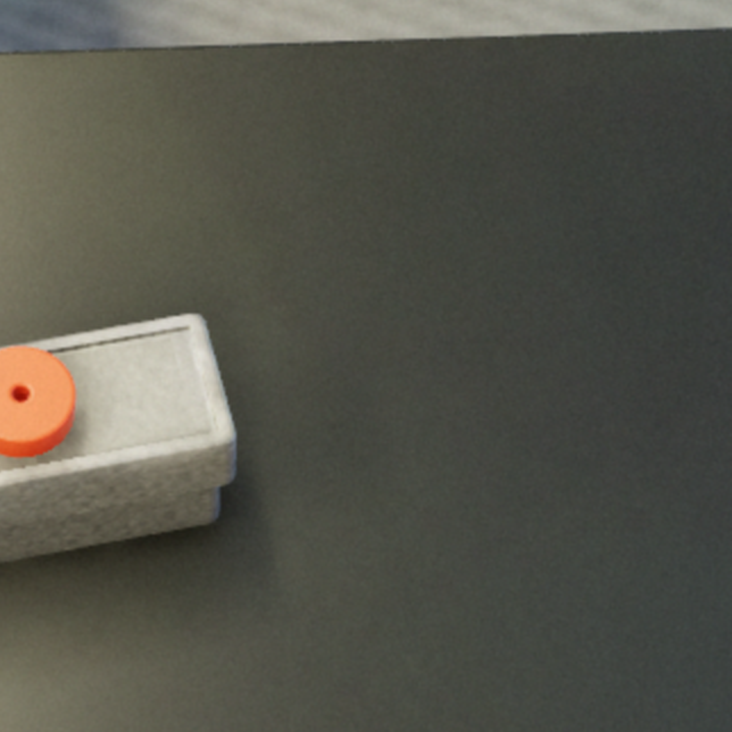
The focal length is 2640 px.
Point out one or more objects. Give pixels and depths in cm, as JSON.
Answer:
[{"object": "grey block", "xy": [167, 414], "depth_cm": 83.0}, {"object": "orange disc", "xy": [5, 410], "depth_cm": 80.9}]

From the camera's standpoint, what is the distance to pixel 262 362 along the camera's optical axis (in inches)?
35.68

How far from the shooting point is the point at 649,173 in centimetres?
96.2

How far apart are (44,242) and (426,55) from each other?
0.535ft

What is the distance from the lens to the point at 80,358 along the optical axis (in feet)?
2.74

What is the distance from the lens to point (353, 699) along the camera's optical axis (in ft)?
2.79

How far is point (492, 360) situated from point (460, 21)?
3.297 feet

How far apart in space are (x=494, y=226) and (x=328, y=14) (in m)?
0.96

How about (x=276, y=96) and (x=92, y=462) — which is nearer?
(x=92, y=462)

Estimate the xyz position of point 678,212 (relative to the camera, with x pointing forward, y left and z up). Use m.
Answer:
(0.955, -0.113, 0.055)

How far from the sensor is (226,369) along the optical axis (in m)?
0.90

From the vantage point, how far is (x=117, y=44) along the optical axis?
6.063ft

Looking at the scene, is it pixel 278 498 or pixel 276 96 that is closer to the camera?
pixel 278 498

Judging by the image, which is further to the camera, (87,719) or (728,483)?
(728,483)

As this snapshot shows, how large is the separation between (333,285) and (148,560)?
0.407 feet

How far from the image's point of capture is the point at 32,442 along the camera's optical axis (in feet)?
2.64

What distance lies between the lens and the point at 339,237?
0.93 meters

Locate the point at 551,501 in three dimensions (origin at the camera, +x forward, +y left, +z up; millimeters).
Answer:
(893, -62, -46)
